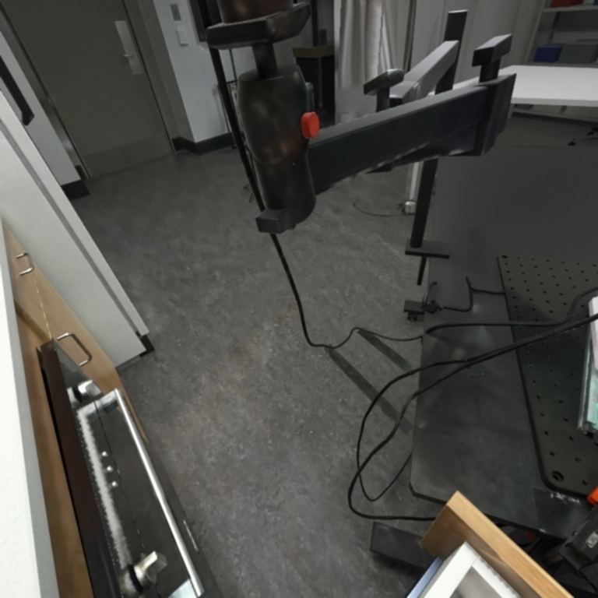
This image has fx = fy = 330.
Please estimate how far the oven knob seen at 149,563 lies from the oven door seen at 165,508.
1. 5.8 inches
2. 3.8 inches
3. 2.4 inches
1.
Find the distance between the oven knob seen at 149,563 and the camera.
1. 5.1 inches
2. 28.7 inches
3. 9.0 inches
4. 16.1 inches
4.
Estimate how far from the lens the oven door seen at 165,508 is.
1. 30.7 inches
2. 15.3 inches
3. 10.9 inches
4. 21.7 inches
4.
